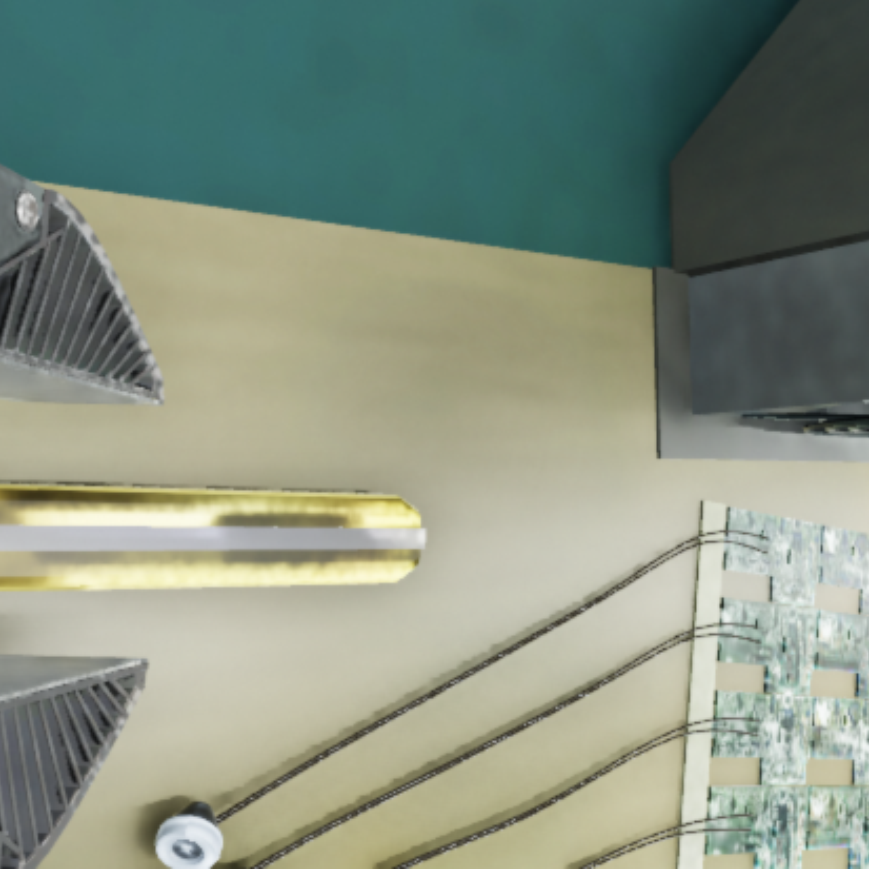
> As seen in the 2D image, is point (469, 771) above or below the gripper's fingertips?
below
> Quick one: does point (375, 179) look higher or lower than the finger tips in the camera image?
higher
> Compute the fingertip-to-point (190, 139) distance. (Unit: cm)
9.2 centimeters
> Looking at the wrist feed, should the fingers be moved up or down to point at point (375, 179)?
up
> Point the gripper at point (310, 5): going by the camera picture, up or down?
up
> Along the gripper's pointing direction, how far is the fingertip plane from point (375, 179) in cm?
7.5 centimeters
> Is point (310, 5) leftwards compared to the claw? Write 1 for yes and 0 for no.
0
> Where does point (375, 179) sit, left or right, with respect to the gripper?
right
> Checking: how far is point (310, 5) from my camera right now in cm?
27.0 centimeters
